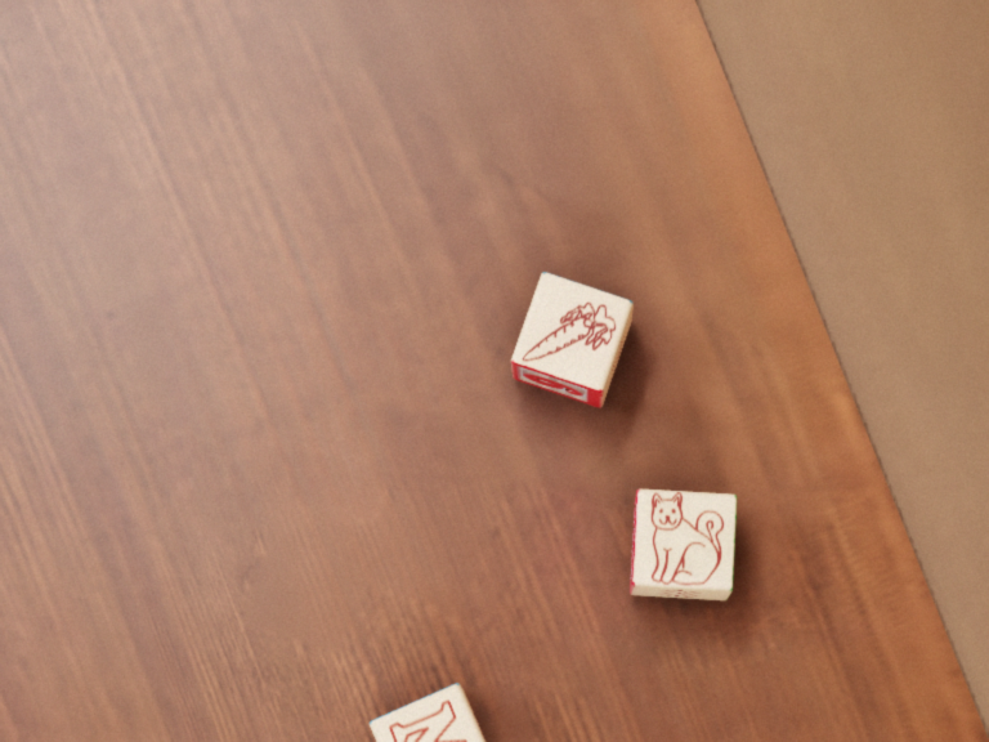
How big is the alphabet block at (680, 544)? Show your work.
Actual size ≈ 3.1 cm
Endpoints: (632, 542), (735, 547)
Size in the image = √((735 − 632)² + (547 − 542)²) = 103 px
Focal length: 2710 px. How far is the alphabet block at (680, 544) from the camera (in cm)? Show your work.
Distance = focal length × actual size ÷ size in the image = 2710 × 3.1 ÷ 103 = 81.6 cm
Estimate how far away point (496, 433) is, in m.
0.851
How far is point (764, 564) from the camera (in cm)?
84.1
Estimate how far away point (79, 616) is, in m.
0.844
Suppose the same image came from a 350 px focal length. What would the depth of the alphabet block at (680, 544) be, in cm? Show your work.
Distance = focal length × actual size ÷ size in the image = 350 × 3.1 ÷ 103 = 10.5 cm
